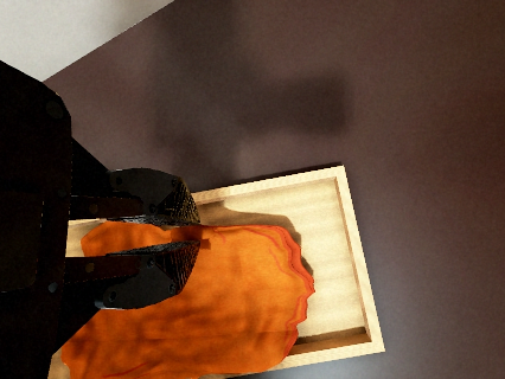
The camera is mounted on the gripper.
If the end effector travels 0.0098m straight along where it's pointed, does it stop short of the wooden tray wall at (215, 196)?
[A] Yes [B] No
[A]

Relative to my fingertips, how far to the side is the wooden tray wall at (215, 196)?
Right: 0.006m

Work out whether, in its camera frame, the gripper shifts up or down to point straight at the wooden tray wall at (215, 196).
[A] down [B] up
[B]

